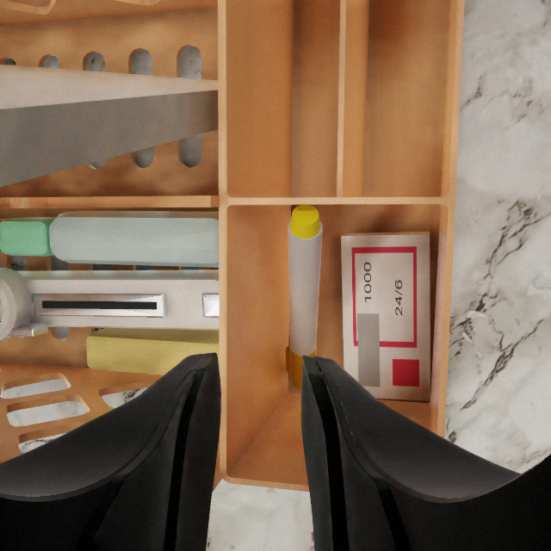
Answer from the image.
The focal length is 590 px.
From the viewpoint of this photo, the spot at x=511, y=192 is 22.8 cm away.
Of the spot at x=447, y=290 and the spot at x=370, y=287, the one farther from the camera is the spot at x=370, y=287.
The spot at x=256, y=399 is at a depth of 20.0 cm.
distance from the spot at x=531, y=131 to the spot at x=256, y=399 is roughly 14.2 cm
